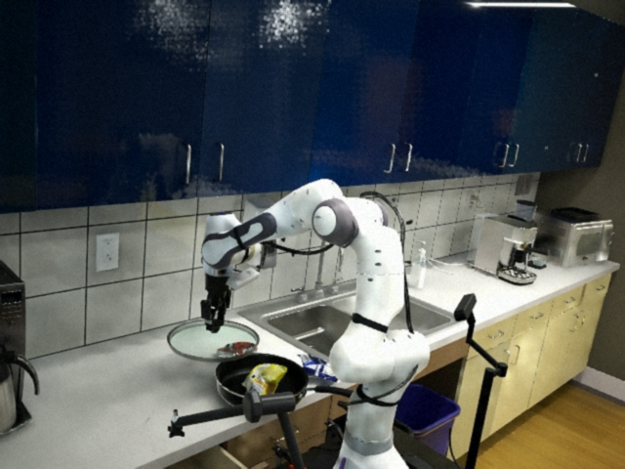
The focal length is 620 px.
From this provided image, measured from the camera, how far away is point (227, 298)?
188.2 cm

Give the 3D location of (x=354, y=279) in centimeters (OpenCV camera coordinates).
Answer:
(19.9, 21.8, 295.8)

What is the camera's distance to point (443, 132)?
2.491m

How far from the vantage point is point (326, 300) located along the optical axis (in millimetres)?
2657

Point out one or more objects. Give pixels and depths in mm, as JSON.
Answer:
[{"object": "glass pan lid", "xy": [229, 342], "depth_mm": 1800}, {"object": "low door", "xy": [506, 405], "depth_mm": 3219}, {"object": "cupboard door", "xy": [520, 154], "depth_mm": 3047}]

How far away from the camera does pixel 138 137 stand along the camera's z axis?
151.3cm

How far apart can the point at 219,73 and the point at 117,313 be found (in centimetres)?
89.6

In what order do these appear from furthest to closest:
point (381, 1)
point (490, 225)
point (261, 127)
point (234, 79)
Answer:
point (490, 225)
point (381, 1)
point (261, 127)
point (234, 79)

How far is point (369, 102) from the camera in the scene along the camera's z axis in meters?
2.107

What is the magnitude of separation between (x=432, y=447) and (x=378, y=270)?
1515 millimetres

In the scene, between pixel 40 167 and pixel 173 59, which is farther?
pixel 173 59

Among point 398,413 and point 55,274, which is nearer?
point 55,274

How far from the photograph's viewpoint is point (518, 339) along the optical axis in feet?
10.131

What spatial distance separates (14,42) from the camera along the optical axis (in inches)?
49.35

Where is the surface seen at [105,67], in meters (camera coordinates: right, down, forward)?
(-0.472, -0.381, 1.407)

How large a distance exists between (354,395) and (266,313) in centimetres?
100.3

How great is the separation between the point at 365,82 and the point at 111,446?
4.421 feet

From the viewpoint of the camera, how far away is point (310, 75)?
6.142 ft
